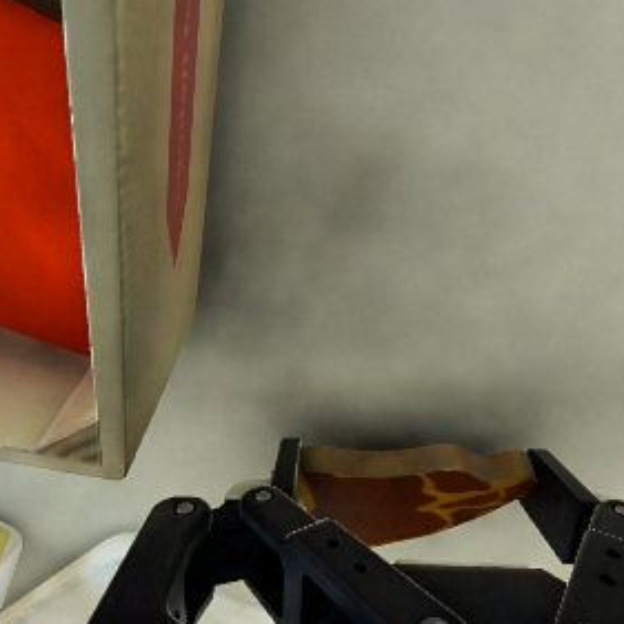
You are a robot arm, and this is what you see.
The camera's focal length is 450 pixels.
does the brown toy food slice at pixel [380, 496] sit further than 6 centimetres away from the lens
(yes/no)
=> yes
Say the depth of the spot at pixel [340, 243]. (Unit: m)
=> about 0.130 metres
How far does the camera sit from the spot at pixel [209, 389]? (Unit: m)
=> about 0.155 metres
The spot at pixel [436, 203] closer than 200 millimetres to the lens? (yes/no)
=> yes
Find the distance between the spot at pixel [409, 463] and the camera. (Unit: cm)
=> about 14.0 centimetres
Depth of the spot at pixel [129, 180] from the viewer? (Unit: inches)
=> about 2.6 inches
